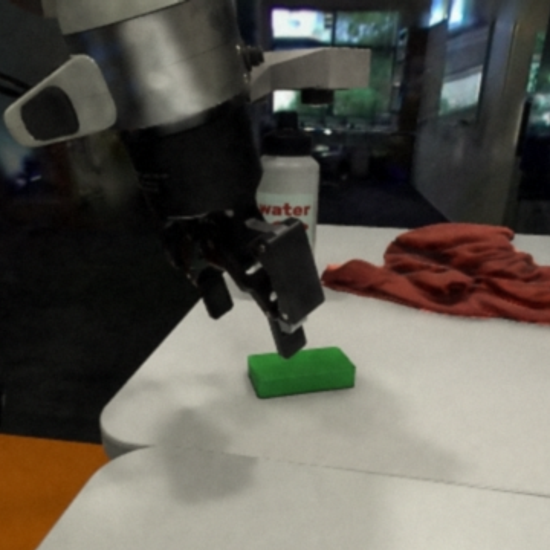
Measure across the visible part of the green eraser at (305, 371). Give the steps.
True span ≈ 10.7 cm
Edges: (249, 377), (354, 366)
Span in the image = √((354 - 249)² + (377 - 366)²) = 106 px
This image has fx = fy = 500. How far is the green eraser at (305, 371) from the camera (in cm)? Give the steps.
Distance from the camera = focal length · true span / span in the image = 500 · 10.7 / 106 = 50.5 cm
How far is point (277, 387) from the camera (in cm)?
48.7
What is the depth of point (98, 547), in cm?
31.2
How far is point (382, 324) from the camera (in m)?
0.66
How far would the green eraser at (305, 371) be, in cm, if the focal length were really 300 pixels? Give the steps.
Distance from the camera = focal length · true span / span in the image = 300 · 10.7 / 106 = 30.3 cm
